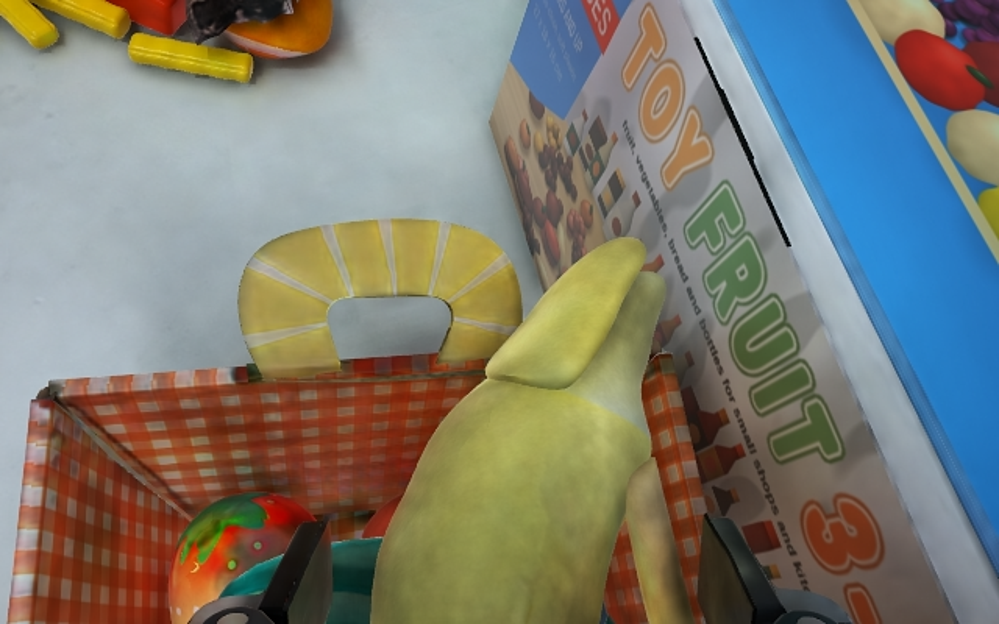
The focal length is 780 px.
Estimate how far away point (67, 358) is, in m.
0.303
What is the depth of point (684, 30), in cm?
21.7
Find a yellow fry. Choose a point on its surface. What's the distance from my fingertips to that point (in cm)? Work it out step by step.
Where the fingertips would meet: at (514, 532), depth ≈ 19.5 cm
Yellow fry: at (223, 66), depth ≈ 35.7 cm
Forward = object depth - fingertip depth = 35.7 - 19.5 = 16.2 cm
Right of the fingertips ≈ -12.9 cm
Down from the fingertips ≈ -16.7 cm
Straight-line distance = sqrt(forward^2 + right^2 + down^2) = sqrt(16.2^2 + (-12.9)^2 + (-16.7)^2) = 26.6 cm
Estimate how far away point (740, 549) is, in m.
0.163
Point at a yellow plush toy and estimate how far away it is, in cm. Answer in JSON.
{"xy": [515, 456], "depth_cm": 17.6}
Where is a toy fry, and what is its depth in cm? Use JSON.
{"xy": [42, 35], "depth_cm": 34.5}
